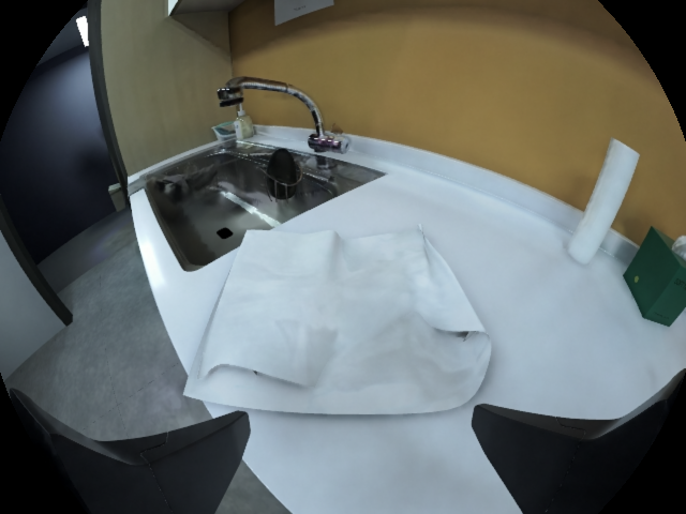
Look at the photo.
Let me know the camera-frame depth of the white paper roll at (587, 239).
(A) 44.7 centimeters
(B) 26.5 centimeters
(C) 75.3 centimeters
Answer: (B) 26.5 centimeters
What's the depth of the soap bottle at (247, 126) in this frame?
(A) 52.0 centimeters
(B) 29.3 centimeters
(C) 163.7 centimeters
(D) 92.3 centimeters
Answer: (D) 92.3 centimeters
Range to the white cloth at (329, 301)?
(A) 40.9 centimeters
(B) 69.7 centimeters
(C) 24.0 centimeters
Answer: (C) 24.0 centimeters
